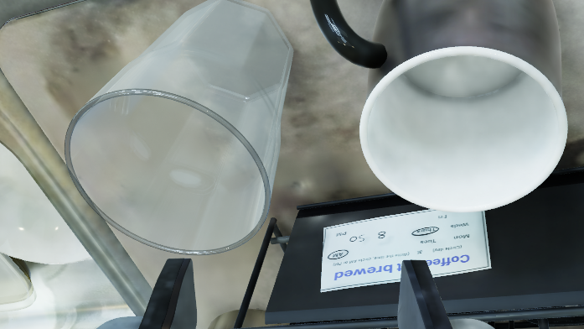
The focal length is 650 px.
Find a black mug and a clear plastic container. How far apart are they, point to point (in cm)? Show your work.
Black mug: pixel (465, 50), depth ≈ 23.8 cm
Clear plastic container: pixel (192, 180), depth ≈ 34.5 cm
Gap across the image ≈ 12.5 cm
Depth gap = 34.5 - 23.8 = 10.7 cm
Straight-line distance = sqrt(gap across the image^2 + depth gap^2) = sqrt(12.5^2 + 10.7^2) = 16.5 cm
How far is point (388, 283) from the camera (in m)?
0.357
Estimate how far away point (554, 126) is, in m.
0.263
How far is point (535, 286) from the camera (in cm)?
32.2
